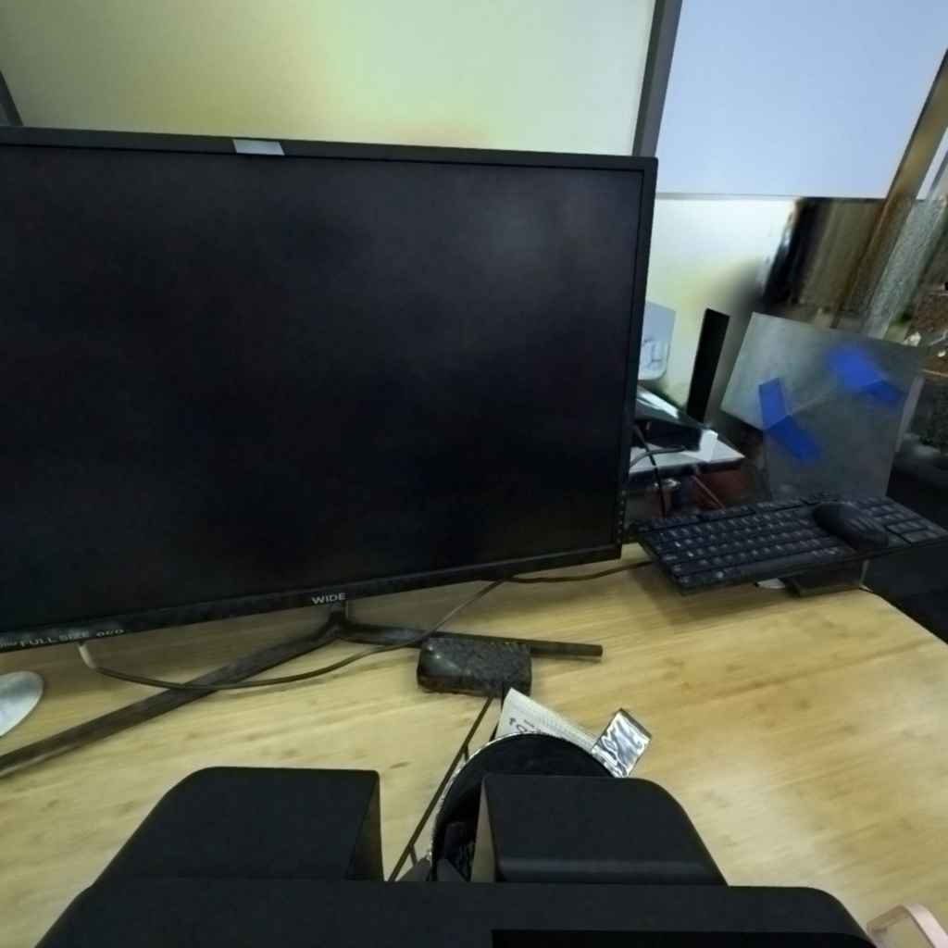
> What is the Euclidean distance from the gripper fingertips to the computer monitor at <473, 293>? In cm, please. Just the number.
40.4
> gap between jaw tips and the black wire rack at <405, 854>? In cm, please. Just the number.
17.1
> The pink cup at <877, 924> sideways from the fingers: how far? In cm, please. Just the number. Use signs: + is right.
27.5
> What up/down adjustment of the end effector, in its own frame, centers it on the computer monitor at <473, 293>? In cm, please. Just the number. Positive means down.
-25.5
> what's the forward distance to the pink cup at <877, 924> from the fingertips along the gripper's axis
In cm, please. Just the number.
11.9
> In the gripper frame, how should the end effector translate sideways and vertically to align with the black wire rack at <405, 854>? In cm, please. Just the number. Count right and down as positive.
[-2.5, 12.4]
